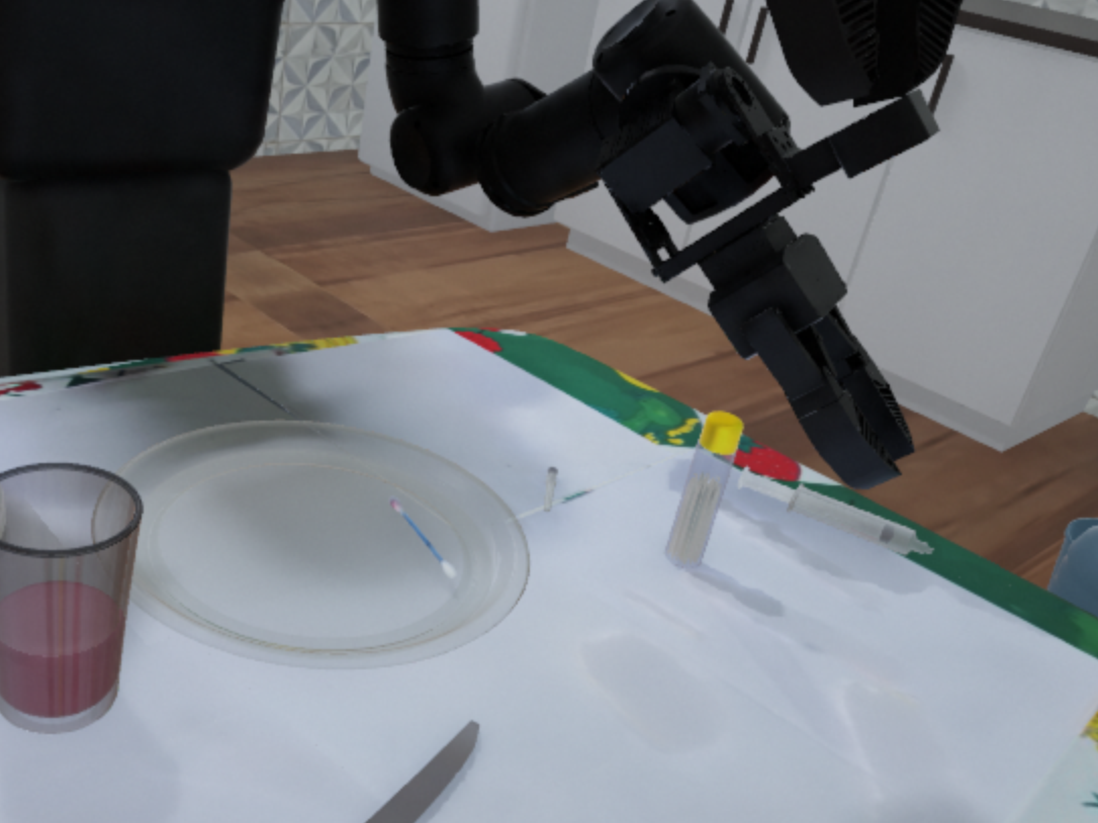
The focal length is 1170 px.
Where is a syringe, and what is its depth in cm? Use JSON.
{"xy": [834, 516], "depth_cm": 74.6}
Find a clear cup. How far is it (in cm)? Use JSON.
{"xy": [71, 611], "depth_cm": 46.1}
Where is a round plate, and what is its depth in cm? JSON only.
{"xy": [342, 593], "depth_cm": 60.4}
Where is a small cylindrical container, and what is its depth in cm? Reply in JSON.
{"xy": [704, 480], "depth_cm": 65.6}
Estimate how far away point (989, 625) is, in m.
0.681
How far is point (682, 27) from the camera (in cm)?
74.2
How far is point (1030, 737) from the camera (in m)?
0.595
